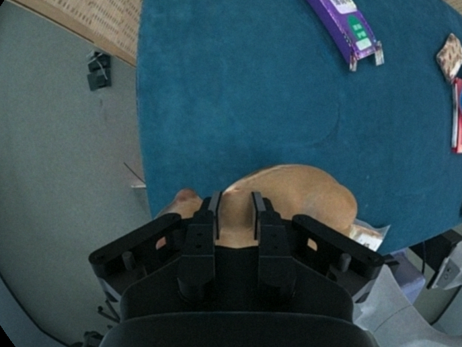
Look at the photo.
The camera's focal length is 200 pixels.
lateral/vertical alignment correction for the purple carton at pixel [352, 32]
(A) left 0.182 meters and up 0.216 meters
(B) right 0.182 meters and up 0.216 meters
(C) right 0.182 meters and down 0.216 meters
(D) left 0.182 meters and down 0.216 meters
B

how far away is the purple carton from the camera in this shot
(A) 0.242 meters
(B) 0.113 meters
A

